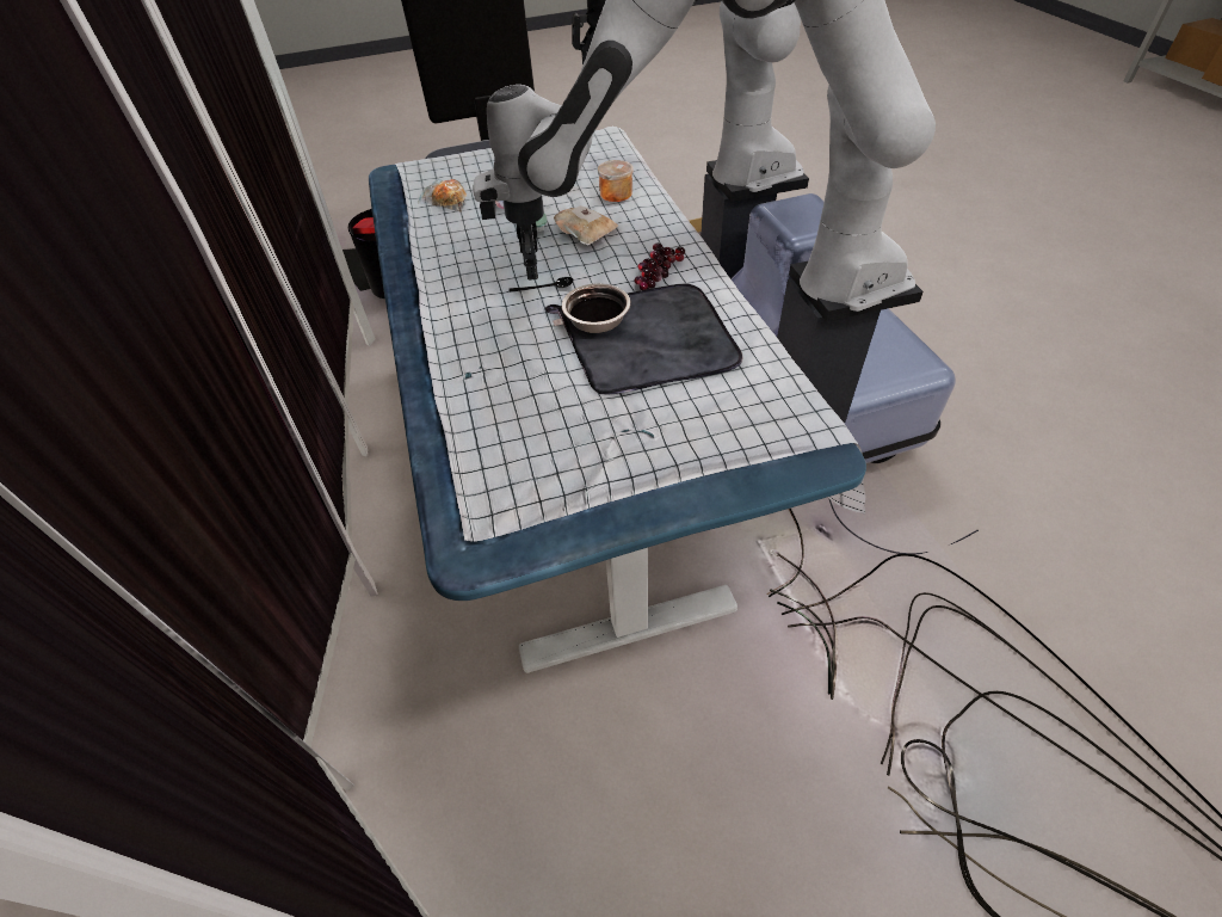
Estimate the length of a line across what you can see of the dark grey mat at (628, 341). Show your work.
Physical size ≈ 29.4 cm
Edges: (575, 350), (724, 326)
Size in pixels = √((724 - 575)² + (350 - 326)²) = 151 px
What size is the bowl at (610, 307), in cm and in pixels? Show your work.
Physical size ≈ 12.9 cm
Edges: (562, 308), (628, 308)
Size in pixels = 628 - 562 = 66 px
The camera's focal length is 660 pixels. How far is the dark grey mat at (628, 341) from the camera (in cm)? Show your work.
Depth = focal length · physical size / size in pixels = 660 · 29.4 / 151 = 128.5 cm
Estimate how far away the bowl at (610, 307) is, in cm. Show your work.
Depth = focal length · physical size / size in pixels = 660 · 12.9 / 66 = 129.0 cm
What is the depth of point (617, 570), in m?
1.364
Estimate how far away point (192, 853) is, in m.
0.435
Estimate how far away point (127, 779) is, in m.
0.431
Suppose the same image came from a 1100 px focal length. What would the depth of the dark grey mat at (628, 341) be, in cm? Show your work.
Depth = focal length · physical size / size in pixels = 1100 · 29.4 / 151 = 214.2 cm
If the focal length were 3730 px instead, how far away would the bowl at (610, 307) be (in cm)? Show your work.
Depth = focal length · physical size / size in pixels = 3730 · 12.9 / 66 = 729.0 cm
